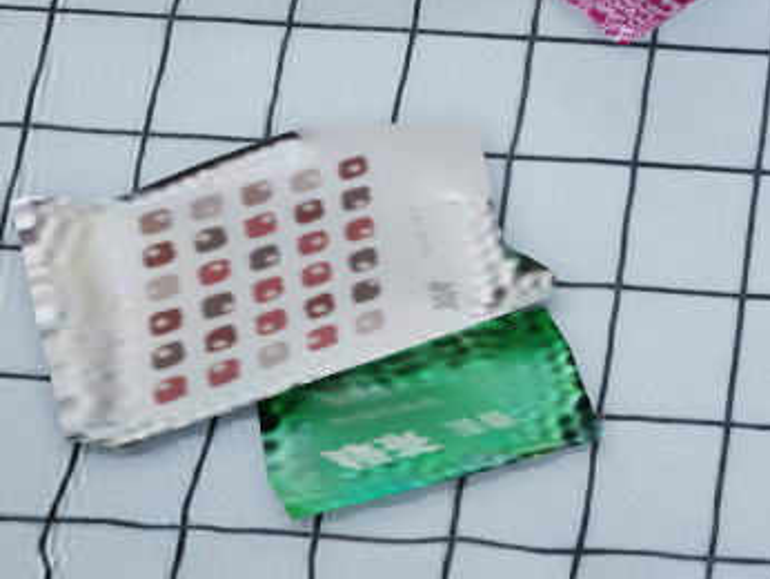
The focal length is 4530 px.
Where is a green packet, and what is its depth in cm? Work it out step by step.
Position in the image: (415, 422)
Endpoints: (265, 459), (578, 369)
Size in the image = √((578 - 265)² + (459 - 369)²) = 326 px
Real size ≈ 9.6 cm
Depth = focal length × real size / size in the image = 4530 × 9.6 / 326 = 133.4 cm
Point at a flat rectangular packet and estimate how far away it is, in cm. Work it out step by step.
Position in the image: (319, 292)
Endpoints: (40, 330), (495, 214)
Size in the image = √((495 - 40)² + (330 - 214)²) = 470 px
Real size ≈ 14.2 cm
Depth = focal length × real size / size in the image = 4530 × 14.2 / 470 = 136.9 cm
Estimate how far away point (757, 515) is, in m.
1.313
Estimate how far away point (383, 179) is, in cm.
139.5
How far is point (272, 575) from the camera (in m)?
1.302
